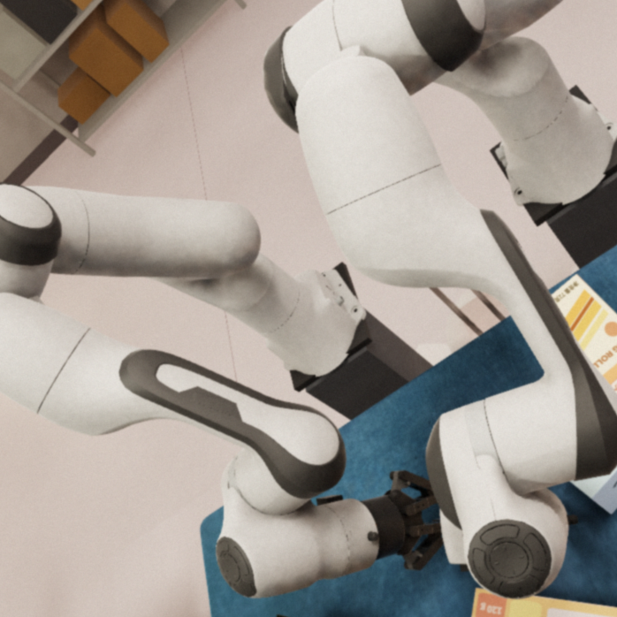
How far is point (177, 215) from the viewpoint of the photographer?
41.02 inches

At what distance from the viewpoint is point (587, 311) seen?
97.7 cm

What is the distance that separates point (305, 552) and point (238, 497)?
9.9 centimetres

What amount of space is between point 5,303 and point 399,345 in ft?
2.727

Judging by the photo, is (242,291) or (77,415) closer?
(77,415)

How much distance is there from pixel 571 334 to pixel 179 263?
1.932ft

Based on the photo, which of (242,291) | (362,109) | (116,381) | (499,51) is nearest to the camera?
(362,109)

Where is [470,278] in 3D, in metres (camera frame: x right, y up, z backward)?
(0.136, 0.025, -0.620)

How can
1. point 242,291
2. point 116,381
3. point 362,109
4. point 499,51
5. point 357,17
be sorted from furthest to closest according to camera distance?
point 242,291, point 499,51, point 116,381, point 357,17, point 362,109

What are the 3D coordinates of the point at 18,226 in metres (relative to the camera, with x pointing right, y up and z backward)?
(-0.299, 0.082, -0.799)

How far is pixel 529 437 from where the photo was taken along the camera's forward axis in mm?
624

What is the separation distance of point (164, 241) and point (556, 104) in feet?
1.866

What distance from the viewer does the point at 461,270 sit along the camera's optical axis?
2.025 ft

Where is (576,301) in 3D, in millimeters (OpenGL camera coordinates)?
(364, 9, -995)

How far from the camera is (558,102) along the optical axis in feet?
3.427

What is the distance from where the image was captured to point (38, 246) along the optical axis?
0.814 metres

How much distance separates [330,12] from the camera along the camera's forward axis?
26.83 inches

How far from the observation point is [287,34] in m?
0.724

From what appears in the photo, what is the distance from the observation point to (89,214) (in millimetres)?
970

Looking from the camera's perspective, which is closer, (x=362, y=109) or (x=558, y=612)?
(x=362, y=109)

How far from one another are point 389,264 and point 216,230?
45.8 cm

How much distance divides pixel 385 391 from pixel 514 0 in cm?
70.7
